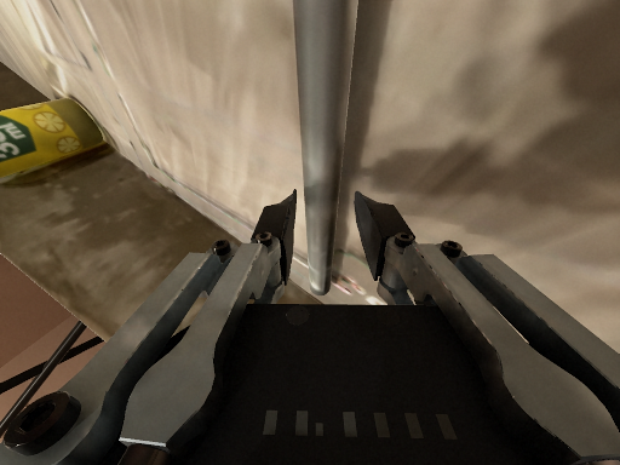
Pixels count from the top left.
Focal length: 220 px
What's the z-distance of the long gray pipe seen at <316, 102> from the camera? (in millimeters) 86 mm
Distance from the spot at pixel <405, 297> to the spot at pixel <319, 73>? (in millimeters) 85 mm
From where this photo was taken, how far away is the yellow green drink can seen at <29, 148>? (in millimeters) 253 mm
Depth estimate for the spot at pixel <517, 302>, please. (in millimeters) 43 mm
